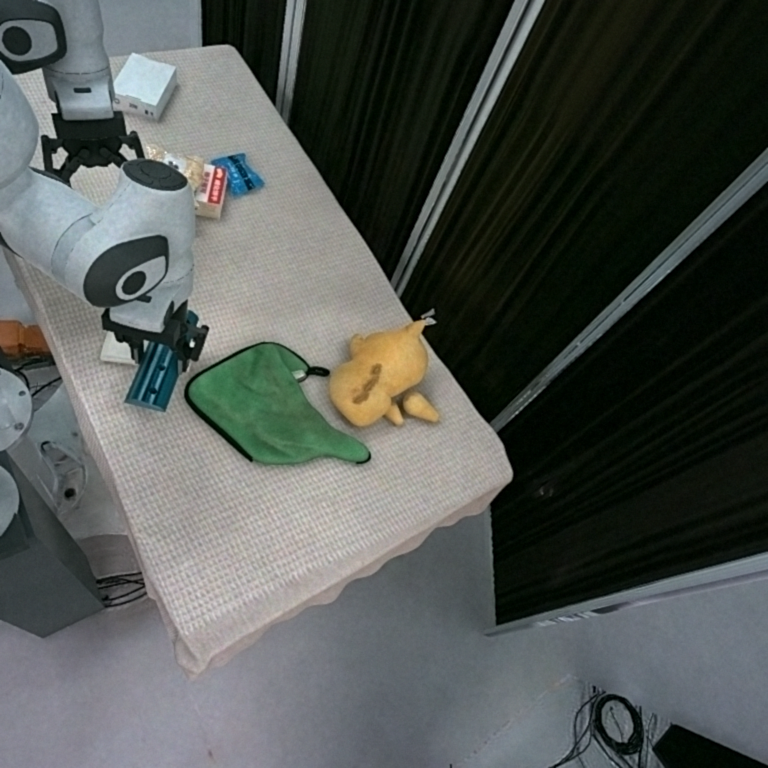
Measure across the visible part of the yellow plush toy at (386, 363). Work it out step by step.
Actual span ~ 14.0 cm
Endpoints: (350, 347), (421, 379)
Span in the image = sqrt((421 - 350)**2 + (379 - 347)**2) = 78 px
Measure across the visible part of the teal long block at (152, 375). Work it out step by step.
Actual span ~ 5.8 cm
Endpoints: (137, 370), (174, 384)
Span in the image = sqrt((174 - 137)**2 + (384 - 370)**2) = 40 px
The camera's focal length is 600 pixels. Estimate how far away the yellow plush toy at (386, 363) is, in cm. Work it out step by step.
Depth = focal length * actual span / span in the image = 600 * 14.0 / 78 = 107.7 cm
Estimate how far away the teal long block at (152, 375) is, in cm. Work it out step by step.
Depth = focal length * actual span / span in the image = 600 * 5.8 / 40 = 87.0 cm
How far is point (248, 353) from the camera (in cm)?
103.9
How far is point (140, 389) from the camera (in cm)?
89.0
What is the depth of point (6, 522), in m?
0.809
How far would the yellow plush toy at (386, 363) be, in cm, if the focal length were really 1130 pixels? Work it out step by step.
Depth = focal length * actual span / span in the image = 1130 * 14.0 / 78 = 202.8 cm
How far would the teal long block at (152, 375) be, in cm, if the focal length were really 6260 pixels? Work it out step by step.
Depth = focal length * actual span / span in the image = 6260 * 5.8 / 40 = 907.7 cm
